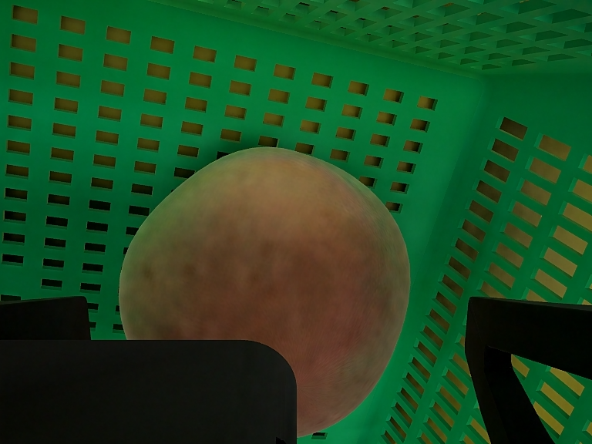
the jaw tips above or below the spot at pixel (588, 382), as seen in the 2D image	above
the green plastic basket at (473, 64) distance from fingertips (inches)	4
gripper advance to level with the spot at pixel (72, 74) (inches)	2
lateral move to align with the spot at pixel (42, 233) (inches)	left by 3
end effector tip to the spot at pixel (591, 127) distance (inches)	4
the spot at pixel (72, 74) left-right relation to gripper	left
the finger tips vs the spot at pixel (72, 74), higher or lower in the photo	lower
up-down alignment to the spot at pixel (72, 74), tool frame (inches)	up by 2
